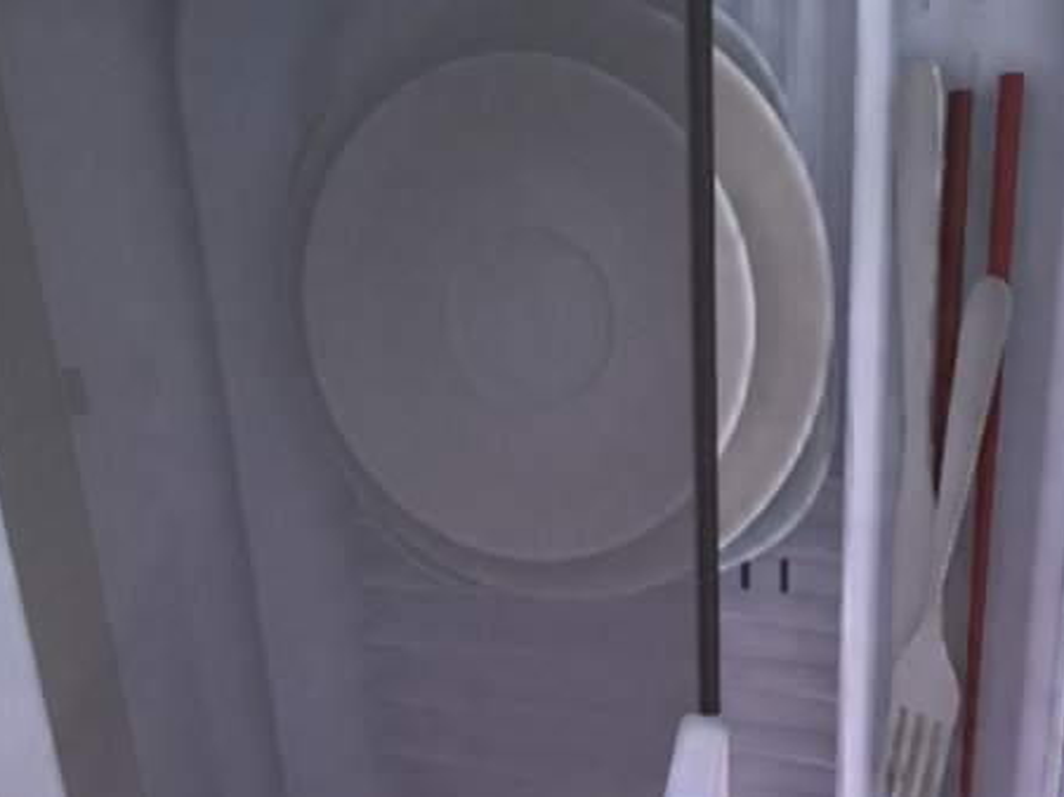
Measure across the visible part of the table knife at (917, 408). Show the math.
True size ~ 16.8 cm
Endpoints: (916, 631), (919, 59)
Apparent size = sqrt((919 - 916)**2 + (631 - 59)**2) = 572 px
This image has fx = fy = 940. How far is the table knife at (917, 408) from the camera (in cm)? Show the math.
Depth = focal length * true size / apparent size = 940 * 16.8 / 572 = 27.6 cm
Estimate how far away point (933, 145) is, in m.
0.258
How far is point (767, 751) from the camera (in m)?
0.333
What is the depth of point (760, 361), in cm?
27.1
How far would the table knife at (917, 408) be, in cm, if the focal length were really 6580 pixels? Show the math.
Depth = focal length * true size / apparent size = 6580 * 16.8 / 572 = 193.3 cm
